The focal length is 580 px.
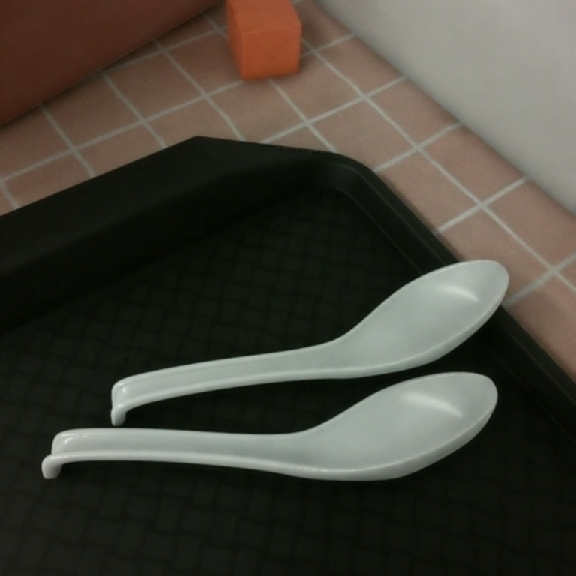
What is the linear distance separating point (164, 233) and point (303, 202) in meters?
0.070

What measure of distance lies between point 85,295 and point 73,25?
0.459ft

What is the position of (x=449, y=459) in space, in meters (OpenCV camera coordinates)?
(0.061, 0.065, 0.219)

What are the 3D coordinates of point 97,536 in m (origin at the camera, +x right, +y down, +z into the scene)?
(-0.065, 0.085, 0.198)

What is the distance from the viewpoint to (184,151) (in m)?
0.259

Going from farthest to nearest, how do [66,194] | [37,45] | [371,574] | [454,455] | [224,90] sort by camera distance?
[224,90], [37,45], [66,194], [454,455], [371,574]

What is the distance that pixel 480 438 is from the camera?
0.223 metres

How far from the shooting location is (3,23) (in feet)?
0.831

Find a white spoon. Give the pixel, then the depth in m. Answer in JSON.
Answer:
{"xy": [387, 344], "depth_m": 0.240}

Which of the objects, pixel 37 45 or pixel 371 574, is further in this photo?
pixel 37 45

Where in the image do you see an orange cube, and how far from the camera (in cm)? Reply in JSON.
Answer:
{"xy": [268, 33], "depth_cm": 30.7}

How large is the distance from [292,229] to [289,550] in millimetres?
138

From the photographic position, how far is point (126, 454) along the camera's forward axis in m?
0.196

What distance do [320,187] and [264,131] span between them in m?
0.051

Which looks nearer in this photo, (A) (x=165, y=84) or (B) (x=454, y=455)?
(B) (x=454, y=455)

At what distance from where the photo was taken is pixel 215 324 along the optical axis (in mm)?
243

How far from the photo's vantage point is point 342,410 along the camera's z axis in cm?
22.6

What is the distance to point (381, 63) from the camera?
0.346m

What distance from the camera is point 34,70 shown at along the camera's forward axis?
0.945 ft
